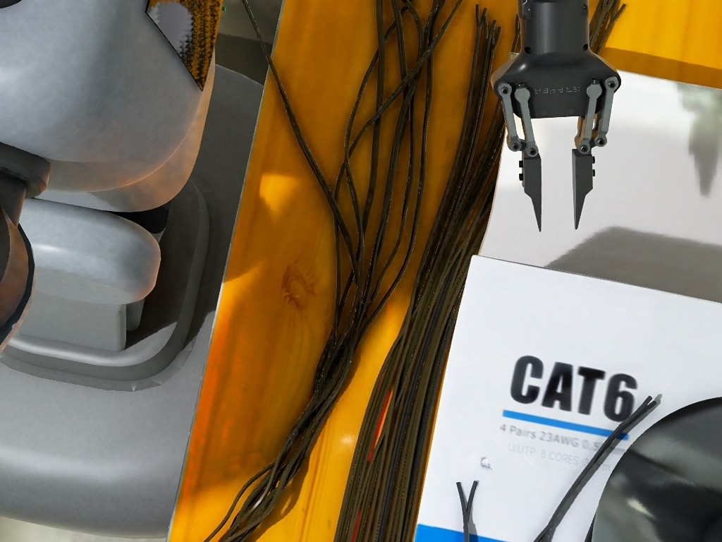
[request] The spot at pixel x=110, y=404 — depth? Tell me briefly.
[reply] Looks like 2.2 m.
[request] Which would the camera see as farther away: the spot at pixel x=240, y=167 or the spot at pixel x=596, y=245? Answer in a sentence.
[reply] The spot at pixel x=240, y=167 sits farther back.
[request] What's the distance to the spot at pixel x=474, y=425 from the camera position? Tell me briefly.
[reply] Depth: 1.5 m.
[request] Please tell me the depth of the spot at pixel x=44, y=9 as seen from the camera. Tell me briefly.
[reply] Roughly 1.2 m.
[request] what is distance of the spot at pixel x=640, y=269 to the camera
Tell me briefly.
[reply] 1.7 m, roughly.
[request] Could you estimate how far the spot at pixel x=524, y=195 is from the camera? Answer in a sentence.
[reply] It's about 1.7 m away.
